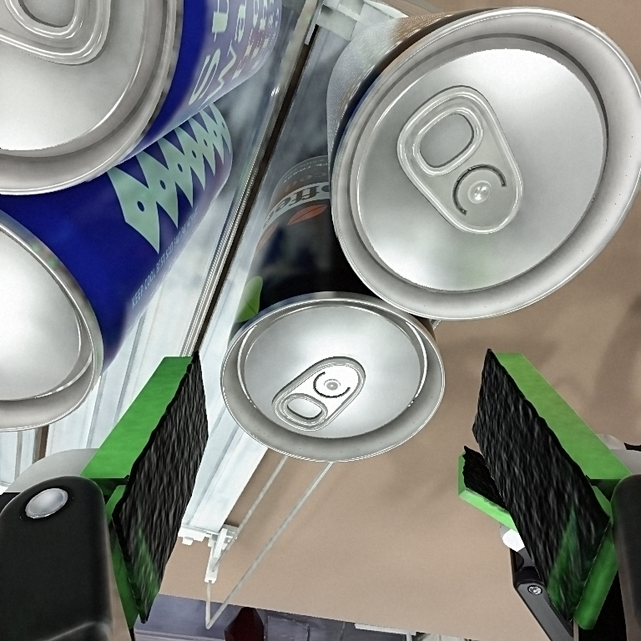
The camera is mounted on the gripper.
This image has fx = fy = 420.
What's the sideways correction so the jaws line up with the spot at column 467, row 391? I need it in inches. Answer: Right by 3.6 in
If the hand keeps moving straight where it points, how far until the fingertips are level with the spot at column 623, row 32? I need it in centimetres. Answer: 10.6 cm
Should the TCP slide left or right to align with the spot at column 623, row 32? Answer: Right
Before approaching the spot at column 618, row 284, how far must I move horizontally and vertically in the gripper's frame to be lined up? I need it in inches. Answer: Right by 6.2 in / down by 0.7 in
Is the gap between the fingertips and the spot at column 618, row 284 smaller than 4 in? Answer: No
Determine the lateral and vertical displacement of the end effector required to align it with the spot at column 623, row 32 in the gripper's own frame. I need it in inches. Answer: Right by 4.5 in / up by 3.7 in
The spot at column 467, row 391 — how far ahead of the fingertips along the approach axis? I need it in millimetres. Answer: 146 mm
